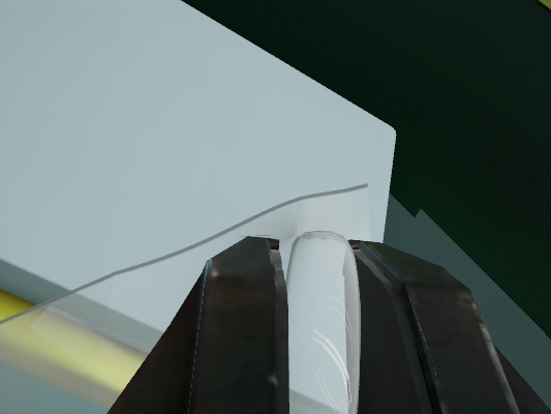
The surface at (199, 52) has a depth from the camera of 0.305 m.
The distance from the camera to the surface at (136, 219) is 0.254 m.
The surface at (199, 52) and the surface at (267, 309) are 0.244 m apart.
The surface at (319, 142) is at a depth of 0.318 m.
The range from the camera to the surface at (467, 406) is 0.063 m.
